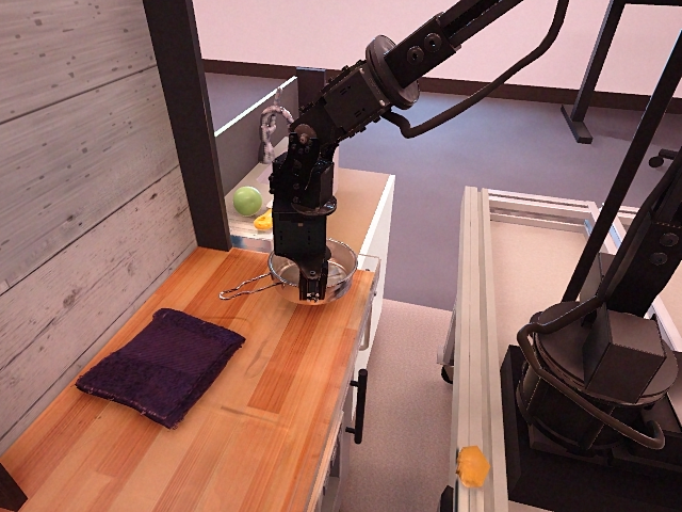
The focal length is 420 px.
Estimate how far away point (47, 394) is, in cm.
36.9
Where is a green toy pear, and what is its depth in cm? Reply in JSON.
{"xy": [243, 196], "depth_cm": 56.8}
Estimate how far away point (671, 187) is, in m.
0.246
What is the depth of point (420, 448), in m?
0.884
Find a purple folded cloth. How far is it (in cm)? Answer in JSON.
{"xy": [192, 361], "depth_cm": 40.2}
